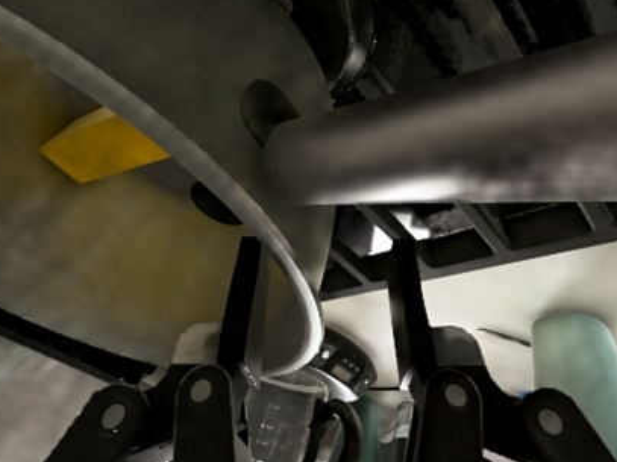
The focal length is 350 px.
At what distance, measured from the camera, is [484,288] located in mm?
300

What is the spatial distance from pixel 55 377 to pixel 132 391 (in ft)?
1.28

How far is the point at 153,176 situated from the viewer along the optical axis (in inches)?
9.00

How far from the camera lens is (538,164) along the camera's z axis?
0.04m

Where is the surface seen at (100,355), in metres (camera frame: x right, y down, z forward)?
(-0.234, 0.128, 0.450)

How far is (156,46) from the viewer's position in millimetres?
66

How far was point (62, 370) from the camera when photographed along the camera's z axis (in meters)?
0.41

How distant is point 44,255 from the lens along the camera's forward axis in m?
0.20

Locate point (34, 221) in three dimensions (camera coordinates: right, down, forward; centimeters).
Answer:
(-14.6, -1.1, 20.0)

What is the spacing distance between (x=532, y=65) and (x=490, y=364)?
446 millimetres

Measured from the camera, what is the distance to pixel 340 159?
0.206 feet

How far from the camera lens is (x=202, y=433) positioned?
0.08m

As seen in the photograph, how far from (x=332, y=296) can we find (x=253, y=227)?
240 millimetres

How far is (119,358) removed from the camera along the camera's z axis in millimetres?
454

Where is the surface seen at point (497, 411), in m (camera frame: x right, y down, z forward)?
(0.044, 0.038, 0.085)
